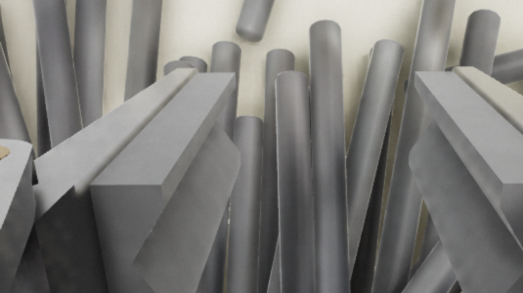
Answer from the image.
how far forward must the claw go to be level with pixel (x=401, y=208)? ~5.1 centimeters
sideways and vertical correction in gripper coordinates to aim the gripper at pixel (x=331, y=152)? right 0.3 centimeters; down 2.7 centimeters
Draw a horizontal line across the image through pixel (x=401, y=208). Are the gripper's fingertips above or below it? above
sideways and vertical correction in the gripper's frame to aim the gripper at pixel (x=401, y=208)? right 2.5 centimeters; down 4.2 centimeters
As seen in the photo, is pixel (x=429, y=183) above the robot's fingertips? no
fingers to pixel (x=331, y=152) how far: ~6.7 centimeters
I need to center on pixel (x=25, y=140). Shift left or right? left
